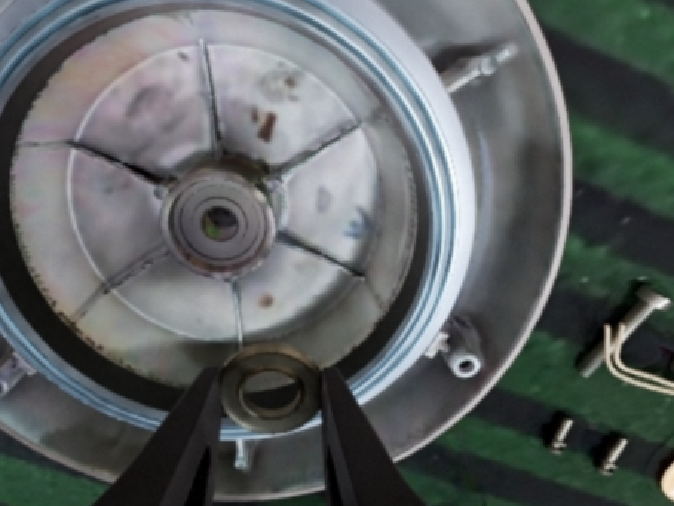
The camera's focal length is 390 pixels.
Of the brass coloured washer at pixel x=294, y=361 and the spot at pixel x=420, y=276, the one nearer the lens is the brass coloured washer at pixel x=294, y=361.
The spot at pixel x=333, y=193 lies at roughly 14.1 centimeters from the camera.
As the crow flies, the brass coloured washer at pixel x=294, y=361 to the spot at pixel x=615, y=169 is 14.1 centimeters.
